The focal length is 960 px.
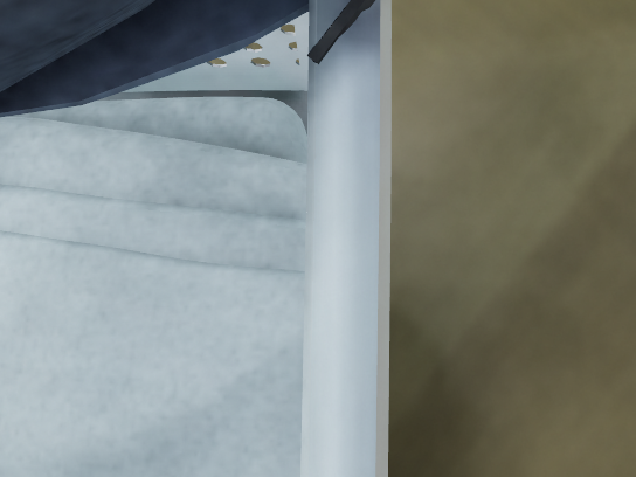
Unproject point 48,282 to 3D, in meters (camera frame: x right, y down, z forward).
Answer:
(-0.077, 0.013, 0.275)

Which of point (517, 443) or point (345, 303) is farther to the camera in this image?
point (517, 443)

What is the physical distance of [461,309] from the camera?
1.299ft

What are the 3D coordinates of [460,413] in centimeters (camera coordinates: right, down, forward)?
(5.8, 7.1, 38.8)

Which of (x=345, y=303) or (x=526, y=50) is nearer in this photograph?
(x=345, y=303)

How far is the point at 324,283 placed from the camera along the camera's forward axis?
0.111 meters

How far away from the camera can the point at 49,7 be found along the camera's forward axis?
0.276ft

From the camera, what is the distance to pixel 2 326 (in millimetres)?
272

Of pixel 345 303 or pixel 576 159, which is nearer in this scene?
pixel 345 303

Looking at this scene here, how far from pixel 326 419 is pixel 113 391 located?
16.5 cm

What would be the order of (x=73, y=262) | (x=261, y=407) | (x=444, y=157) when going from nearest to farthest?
(x=261, y=407) → (x=73, y=262) → (x=444, y=157)

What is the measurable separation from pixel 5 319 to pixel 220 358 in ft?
0.210

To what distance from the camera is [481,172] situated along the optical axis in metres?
0.407

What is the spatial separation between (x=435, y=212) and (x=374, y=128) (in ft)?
0.967

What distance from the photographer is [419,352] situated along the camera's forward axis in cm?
39.4

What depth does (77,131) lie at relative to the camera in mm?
298

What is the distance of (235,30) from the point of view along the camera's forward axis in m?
0.120

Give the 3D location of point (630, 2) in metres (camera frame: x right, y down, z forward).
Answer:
(0.135, -0.102, 0.414)

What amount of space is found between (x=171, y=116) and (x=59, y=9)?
0.225 meters

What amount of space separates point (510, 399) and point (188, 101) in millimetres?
179

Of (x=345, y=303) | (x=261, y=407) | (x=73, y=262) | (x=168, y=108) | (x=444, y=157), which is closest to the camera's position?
(x=345, y=303)

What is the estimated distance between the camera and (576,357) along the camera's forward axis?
0.387 m

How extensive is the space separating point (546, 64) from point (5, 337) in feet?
0.840
